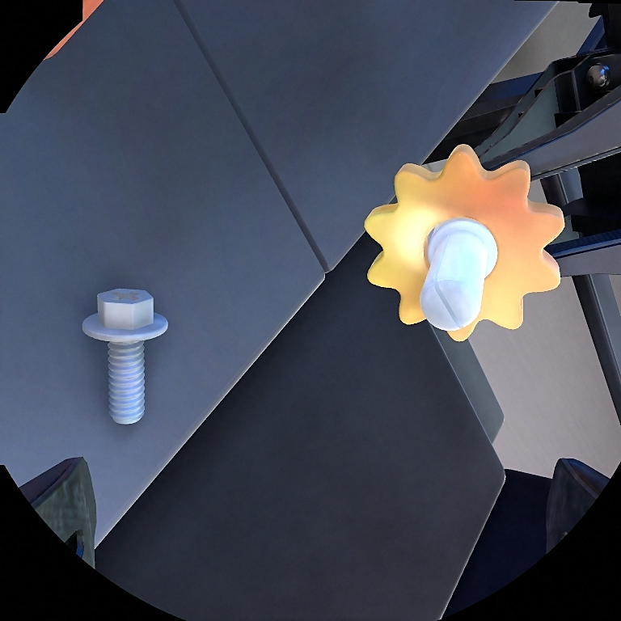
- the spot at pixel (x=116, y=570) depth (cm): 43.3
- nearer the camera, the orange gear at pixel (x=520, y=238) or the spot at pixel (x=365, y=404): orange gear at pixel (x=520, y=238)
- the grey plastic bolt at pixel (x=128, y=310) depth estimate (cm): 24.6
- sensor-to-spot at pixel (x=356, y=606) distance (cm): 61.6
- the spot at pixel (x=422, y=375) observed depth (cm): 68.1
